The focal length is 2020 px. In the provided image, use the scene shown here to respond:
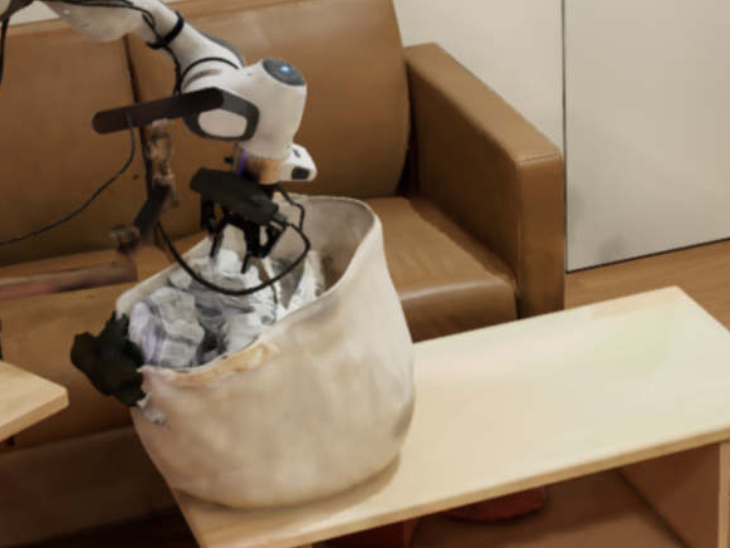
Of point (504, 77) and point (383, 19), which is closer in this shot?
point (383, 19)

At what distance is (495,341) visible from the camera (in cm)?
363.8

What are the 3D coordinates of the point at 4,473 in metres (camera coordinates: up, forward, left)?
(-0.359, 3.669, 0.650)

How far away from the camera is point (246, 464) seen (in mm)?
3094

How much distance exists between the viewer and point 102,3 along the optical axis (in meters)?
2.827

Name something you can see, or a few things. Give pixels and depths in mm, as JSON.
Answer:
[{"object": "white laundry bag", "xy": [326, 383], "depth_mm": 3071}, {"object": "dark garment", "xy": [98, 365], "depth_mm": 3031}]

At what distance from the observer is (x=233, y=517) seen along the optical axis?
3.168 meters

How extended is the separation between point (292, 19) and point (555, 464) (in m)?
1.331

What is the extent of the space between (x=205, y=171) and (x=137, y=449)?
0.889 metres

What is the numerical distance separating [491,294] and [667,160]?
3.653 ft

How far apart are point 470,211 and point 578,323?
47.1 cm

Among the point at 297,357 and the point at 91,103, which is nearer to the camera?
the point at 297,357

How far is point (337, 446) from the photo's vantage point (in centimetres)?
312.5

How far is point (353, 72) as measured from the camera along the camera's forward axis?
4215 millimetres

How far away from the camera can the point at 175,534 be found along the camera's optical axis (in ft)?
12.930

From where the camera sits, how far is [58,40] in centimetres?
405.1

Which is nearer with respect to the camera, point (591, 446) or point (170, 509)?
point (591, 446)

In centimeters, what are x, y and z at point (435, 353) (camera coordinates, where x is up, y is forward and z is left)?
(-14.3, 360.9, -12.6)
